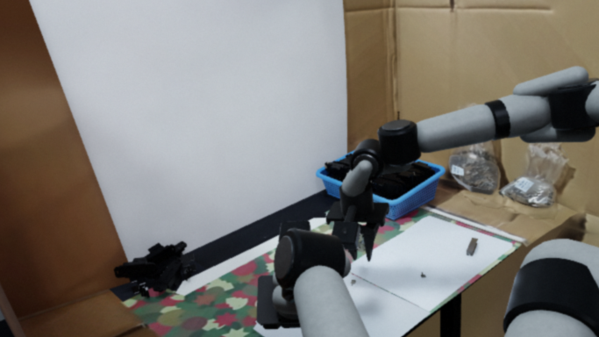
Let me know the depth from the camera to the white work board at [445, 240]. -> about 112.2 centimeters
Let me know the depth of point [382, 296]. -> about 97.5 centimeters
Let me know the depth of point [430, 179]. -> about 123.3 centimeters
